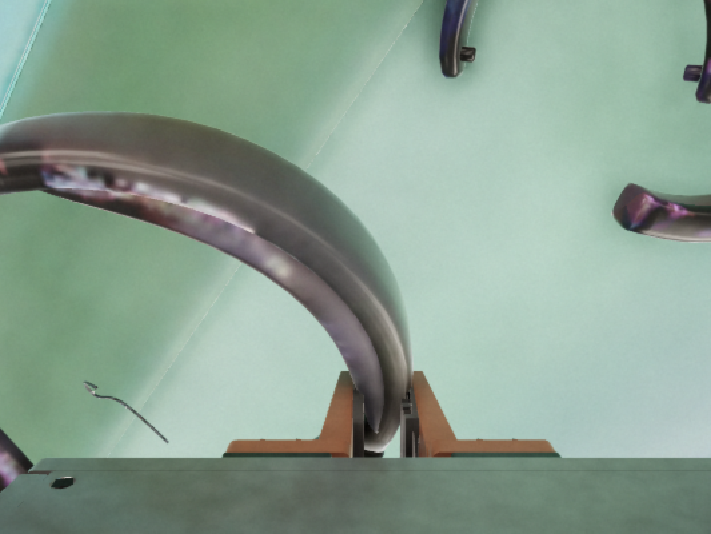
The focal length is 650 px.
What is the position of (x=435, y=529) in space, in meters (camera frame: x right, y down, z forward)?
(0.013, 0.043, 0.107)

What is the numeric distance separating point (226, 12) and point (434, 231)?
0.385 ft

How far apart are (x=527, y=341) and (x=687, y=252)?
7.9 cm

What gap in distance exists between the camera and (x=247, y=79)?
0.24m

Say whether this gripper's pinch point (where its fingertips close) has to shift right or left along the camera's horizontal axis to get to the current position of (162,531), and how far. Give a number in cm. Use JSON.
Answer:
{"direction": "left", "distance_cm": 4.0}

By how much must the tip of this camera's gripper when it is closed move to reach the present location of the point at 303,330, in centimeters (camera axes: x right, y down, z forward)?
(-3.2, -1.7, 9.3)

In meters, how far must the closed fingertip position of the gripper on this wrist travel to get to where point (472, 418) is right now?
0.14

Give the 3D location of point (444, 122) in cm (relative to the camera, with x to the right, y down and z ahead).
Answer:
(3.4, -5.6, 25.1)

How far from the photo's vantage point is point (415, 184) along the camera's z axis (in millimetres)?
265

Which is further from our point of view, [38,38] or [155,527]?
[38,38]

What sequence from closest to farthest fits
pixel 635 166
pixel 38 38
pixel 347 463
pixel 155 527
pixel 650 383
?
pixel 155 527, pixel 347 463, pixel 38 38, pixel 635 166, pixel 650 383

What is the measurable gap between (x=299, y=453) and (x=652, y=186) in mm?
198

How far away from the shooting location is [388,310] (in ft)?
0.56

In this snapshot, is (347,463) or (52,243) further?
(52,243)

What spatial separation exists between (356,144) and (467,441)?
14.2 centimetres

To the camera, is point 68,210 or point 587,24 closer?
point 587,24

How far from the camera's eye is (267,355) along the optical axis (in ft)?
1.01

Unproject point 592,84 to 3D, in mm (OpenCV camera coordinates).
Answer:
(89, -68, 245)

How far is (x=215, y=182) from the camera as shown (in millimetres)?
146

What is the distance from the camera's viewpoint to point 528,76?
0.24m

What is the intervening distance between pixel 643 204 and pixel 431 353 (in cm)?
11.9

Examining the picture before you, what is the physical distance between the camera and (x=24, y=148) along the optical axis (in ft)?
0.47

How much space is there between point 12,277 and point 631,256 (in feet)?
0.88

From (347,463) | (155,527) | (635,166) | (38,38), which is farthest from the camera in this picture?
(635,166)

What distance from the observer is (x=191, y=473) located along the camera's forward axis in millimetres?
125

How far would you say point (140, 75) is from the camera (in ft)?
0.78

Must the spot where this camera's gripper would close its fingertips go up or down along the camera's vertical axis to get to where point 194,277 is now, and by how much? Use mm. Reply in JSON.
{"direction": "up", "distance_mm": 42}
